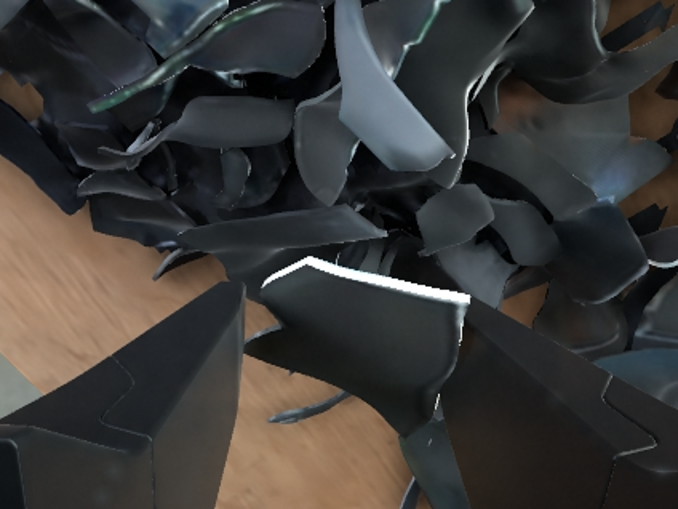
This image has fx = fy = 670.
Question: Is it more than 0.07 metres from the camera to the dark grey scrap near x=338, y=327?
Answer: yes

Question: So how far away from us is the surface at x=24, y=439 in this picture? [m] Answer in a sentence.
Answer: The surface at x=24, y=439 lies at roughly 0.035 metres from the camera.

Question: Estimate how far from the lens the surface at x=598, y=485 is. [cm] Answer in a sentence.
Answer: Seen from the camera, the surface at x=598, y=485 lies at a depth of 6.4 centimetres.

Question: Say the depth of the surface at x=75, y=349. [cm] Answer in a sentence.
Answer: Seen from the camera, the surface at x=75, y=349 lies at a depth of 22.0 centimetres.

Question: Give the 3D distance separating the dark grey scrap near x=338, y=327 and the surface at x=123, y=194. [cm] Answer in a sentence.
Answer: The surface at x=123, y=194 lies at a distance from the dark grey scrap near x=338, y=327 of about 11.3 centimetres.

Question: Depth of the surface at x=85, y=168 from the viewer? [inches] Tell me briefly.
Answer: The surface at x=85, y=168 is at a depth of 7.5 inches.

